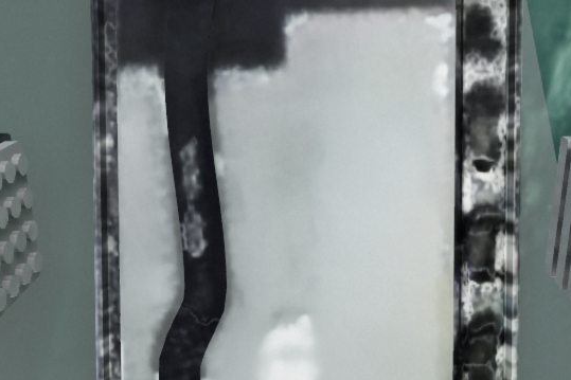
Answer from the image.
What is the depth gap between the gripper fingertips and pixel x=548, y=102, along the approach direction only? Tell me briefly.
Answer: 15 mm.
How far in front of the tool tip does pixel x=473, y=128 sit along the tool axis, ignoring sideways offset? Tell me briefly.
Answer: About 6 mm.
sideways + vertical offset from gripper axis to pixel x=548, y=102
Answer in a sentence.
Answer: It's 48 mm right and 12 mm up in the gripper's frame.
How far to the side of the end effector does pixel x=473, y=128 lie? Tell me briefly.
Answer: 31 mm right, approximately.
